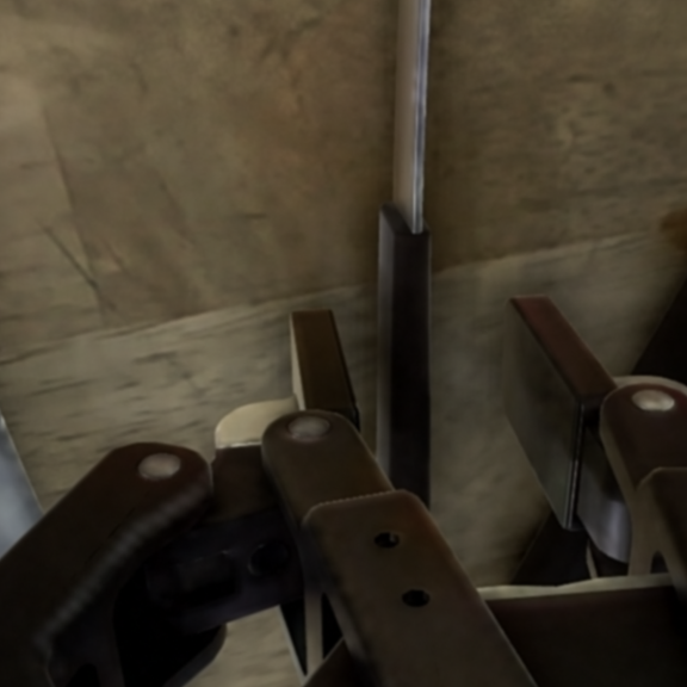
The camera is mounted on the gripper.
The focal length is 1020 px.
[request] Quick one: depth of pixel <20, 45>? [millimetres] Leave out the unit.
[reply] 152
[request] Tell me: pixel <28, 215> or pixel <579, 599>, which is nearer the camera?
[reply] pixel <579, 599>
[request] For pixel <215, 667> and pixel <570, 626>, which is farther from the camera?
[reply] pixel <215, 667>
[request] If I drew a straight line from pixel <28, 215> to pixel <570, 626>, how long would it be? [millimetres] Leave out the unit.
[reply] 109
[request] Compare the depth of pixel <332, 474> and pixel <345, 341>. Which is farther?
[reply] pixel <345, 341>
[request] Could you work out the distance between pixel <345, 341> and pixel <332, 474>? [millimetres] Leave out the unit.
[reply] 66
